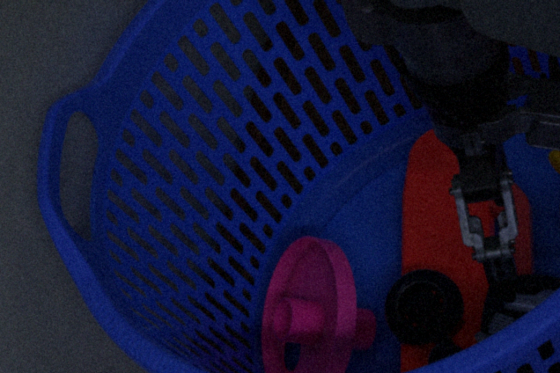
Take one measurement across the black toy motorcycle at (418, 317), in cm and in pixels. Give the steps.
Physical span: about 6.2 cm
Opposite edges: (390, 330), (463, 299)
Apparent span = sqrt((463 - 390)^2 + (330 - 299)^2) = 79 px
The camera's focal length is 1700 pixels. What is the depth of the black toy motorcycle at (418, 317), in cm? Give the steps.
Distance from the camera = focal length * physical span / apparent span = 1700 * 6.2 / 79 = 133.4 cm
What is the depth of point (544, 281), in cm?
132.1
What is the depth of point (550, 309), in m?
1.05
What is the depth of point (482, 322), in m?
1.31
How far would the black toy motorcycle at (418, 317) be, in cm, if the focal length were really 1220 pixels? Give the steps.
Distance from the camera = focal length * physical span / apparent span = 1220 * 6.2 / 79 = 95.7 cm
